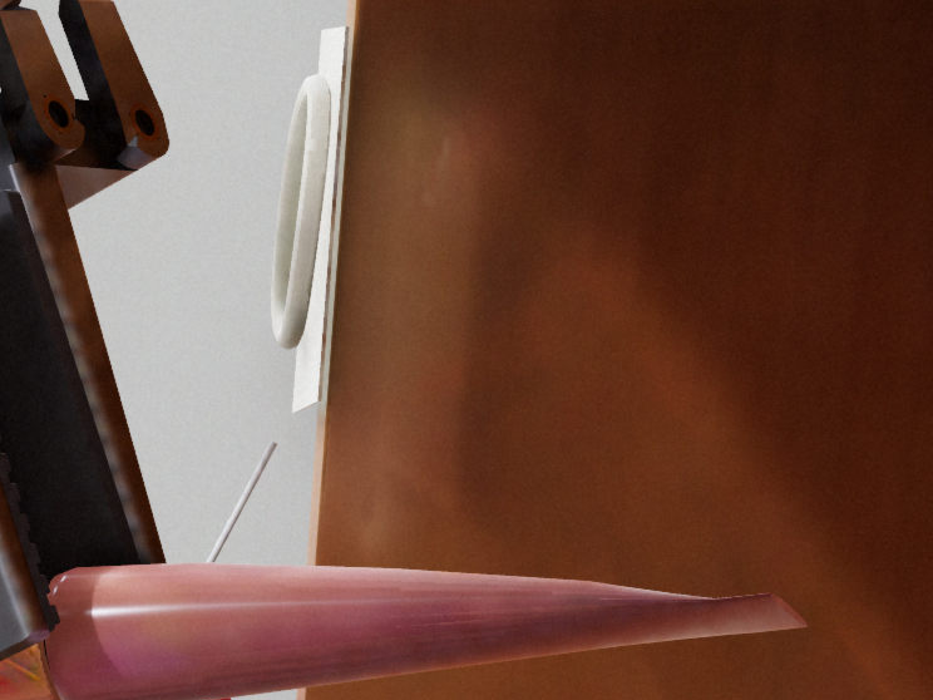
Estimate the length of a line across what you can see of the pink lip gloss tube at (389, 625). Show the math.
Real size ≈ 9.6 cm
Opposite edges: (43, 643), (789, 606)
Apparent size = √((789 - 43)² + (643 - 606)²) = 747 px
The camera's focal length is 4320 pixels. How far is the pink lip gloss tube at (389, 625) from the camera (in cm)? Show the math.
Distance from the camera = focal length × real size / apparent size = 4320 × 9.6 / 747 = 55.5 cm
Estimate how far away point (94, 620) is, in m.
0.556
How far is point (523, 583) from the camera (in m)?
0.539
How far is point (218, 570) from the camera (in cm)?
55.5
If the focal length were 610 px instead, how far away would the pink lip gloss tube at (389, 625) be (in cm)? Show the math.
Distance from the camera = focal length × real size / apparent size = 610 × 9.6 / 747 = 7.8 cm
